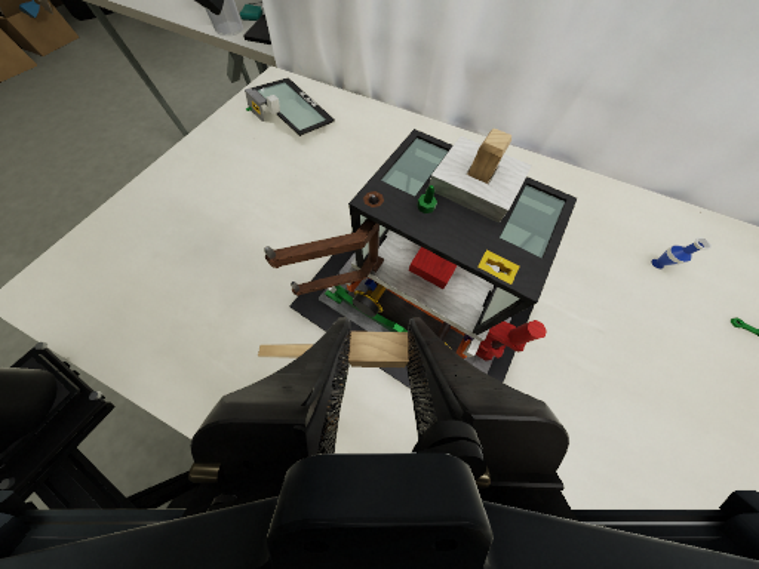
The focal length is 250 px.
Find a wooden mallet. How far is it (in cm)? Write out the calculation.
Location: (365, 350)
Endpoints: (378, 331), (378, 367)
Size in the image = 367 - 331 = 36 px
Real size ≈ 1.7 cm
Distance from the camera = focal length * real size / size in the image = 250 * 1.7 / 36 = 11.8 cm
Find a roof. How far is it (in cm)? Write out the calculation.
Location: (521, 225)
Endpoints: (386, 158), (557, 248)
Size in the image = sqrt((557 - 386)^2 + (248 - 158)^2) = 193 px
Real size ≈ 14.8 cm
Distance from the camera = focal length * real size / size in the image = 250 * 14.8 / 193 = 19.2 cm
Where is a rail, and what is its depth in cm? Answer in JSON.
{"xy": [341, 295], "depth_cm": 33.5}
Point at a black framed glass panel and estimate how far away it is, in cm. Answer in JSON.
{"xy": [291, 102], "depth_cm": 51.3}
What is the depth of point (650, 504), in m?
0.281
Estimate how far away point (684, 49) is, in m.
0.328
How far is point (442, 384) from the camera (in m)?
0.063
